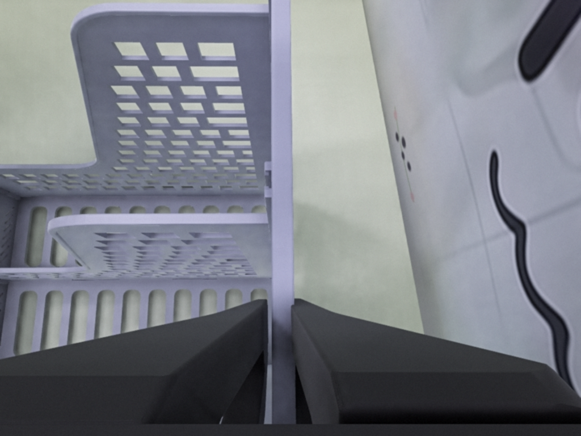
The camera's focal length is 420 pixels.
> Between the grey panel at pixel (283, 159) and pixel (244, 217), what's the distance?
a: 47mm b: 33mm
a
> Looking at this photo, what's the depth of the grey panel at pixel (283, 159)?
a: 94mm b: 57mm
a
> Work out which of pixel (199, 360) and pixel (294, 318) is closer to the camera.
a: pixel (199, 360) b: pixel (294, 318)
a
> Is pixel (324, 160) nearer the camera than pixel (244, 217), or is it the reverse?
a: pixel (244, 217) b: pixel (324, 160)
a
